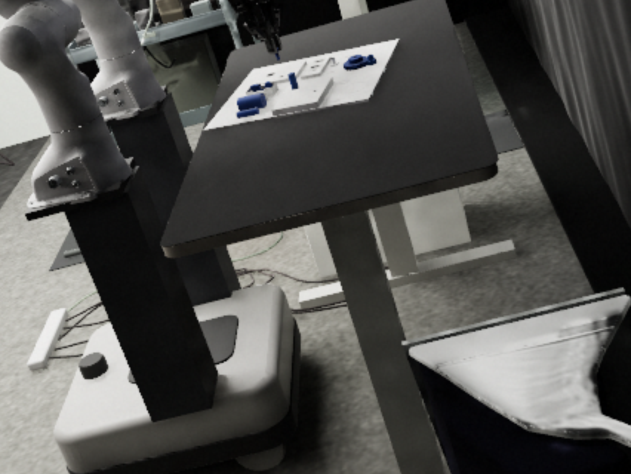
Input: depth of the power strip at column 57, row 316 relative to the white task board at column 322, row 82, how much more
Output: 1.14 m
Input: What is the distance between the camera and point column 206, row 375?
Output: 2.37 m
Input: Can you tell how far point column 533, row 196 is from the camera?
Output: 3.32 m
